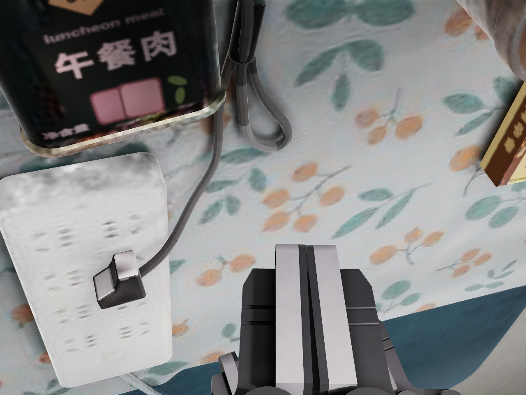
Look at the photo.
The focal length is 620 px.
How far must you still advance to be level with the spot at pixel (71, 39)? Answer in centimetres. Roughly is fine. 12 centimeters
Align with the spot at pixel (71, 39): left or right? Left
How far is the spot at pixel (187, 349) laterally from where the fingertips are? Answer in centimetres. Roughly is fine. 8 centimeters to the left
Operator question: is the spot at pixel (515, 98) to the gripper's left in this view? Return a boolean. False
how far do the fingers have to go forward to get to the spot at pixel (187, 349)
Answer in centimetres. Roughly is fine. 24 centimeters
I want to know how far the spot at pixel (515, 98) is from the camera. Answer in centimetres. Roughly is fine. 43 centimeters
